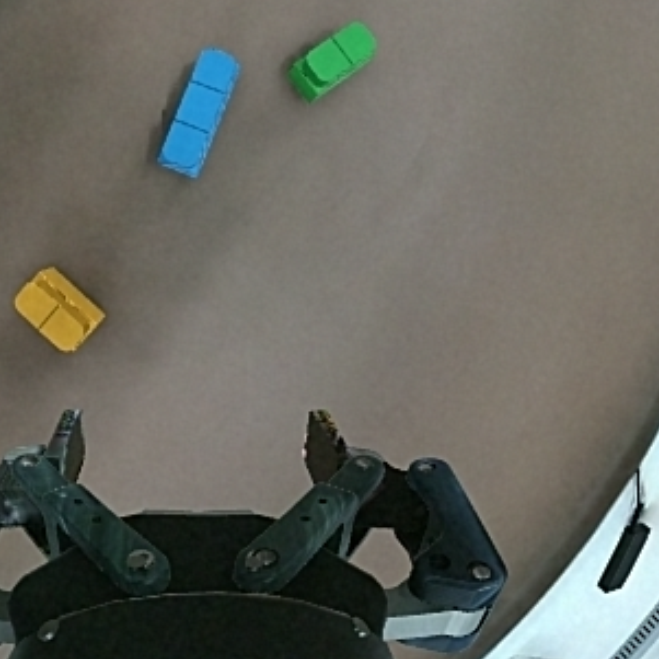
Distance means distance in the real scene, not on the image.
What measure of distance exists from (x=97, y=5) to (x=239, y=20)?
5.02 inches

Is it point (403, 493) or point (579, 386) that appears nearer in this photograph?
point (403, 493)

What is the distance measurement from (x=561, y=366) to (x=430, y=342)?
0.175 meters

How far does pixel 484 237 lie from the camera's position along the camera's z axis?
468mm

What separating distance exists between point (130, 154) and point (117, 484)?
30.5 centimetres

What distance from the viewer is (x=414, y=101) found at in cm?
42.2

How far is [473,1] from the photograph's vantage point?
1.364 feet

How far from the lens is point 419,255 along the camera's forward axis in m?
0.453

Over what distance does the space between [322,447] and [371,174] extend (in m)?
0.306

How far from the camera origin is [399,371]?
0.475 m

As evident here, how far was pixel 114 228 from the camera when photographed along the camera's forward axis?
15.03 inches

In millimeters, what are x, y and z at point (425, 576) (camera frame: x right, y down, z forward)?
(25, 58, 109)

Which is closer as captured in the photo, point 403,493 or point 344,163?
point 403,493

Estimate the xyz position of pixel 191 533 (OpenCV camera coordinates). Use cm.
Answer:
(-3.1, 5.2, 11.7)

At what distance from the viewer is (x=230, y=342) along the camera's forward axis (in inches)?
16.87

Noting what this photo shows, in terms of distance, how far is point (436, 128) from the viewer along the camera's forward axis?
43.2 cm

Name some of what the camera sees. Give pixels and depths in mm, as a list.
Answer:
- green block [322,75]: 342 mm
- blue block [187,141]: 328 mm
- yellow block [53,296]: 334 mm

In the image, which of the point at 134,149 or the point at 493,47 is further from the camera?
the point at 493,47
